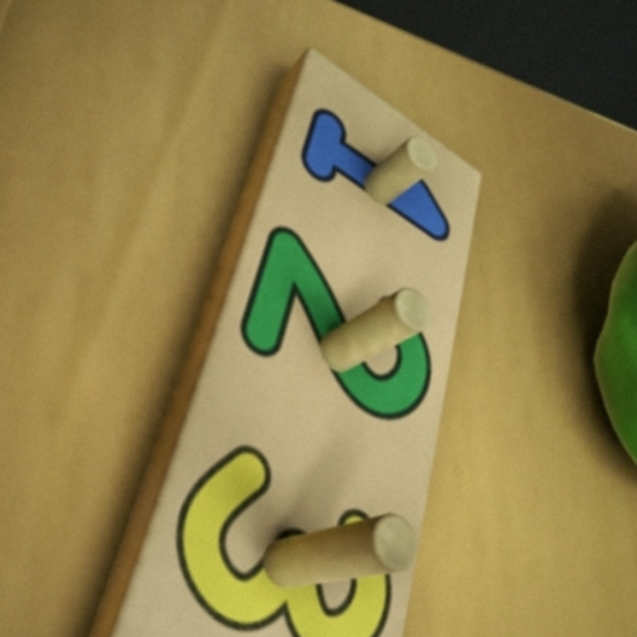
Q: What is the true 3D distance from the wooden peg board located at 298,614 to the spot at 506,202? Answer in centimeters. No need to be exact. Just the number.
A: 13
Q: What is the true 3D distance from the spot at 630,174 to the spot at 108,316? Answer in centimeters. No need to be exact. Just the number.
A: 17
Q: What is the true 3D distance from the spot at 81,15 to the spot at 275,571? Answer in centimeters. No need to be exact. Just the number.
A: 12
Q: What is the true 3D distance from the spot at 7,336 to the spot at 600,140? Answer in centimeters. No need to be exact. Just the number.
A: 19
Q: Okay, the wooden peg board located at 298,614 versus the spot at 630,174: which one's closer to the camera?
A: wooden peg board located at 298,614
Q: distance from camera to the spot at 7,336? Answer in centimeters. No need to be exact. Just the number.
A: 14
